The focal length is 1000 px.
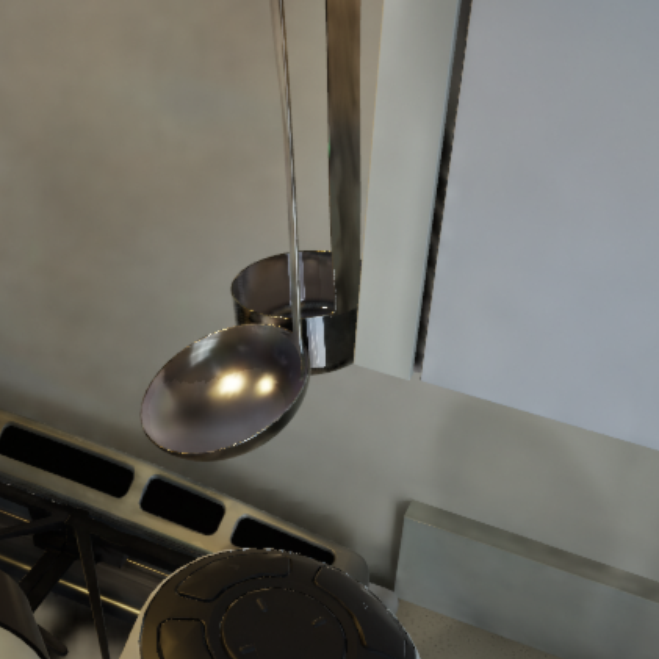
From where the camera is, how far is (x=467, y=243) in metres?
0.283

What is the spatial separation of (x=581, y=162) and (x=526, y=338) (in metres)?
0.058

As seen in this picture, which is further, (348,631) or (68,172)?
(68,172)

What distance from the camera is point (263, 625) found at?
245 millimetres

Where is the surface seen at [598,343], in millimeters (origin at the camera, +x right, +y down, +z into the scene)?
(77, 4, 284)

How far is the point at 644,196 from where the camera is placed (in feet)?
0.837

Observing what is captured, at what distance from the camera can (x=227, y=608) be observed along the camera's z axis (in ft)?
0.812

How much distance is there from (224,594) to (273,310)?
1.016 ft

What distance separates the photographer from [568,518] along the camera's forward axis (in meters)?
0.767

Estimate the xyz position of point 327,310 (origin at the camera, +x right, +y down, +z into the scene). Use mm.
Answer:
(-1, -10, 552)

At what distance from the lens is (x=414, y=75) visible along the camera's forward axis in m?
0.260

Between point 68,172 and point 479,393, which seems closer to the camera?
point 479,393

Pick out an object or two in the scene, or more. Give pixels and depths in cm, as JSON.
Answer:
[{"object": "hanging measuring ladle", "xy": [326, 282], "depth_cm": 54.8}, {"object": "hanging metal ladle", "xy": [201, 387], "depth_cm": 49.0}]

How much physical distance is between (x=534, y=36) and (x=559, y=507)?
0.575 m

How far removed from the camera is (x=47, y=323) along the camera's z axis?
34.86 inches

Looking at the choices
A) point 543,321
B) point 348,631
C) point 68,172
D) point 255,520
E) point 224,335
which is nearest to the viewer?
point 348,631

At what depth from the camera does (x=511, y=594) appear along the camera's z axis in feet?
2.650

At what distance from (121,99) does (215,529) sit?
36.1 cm
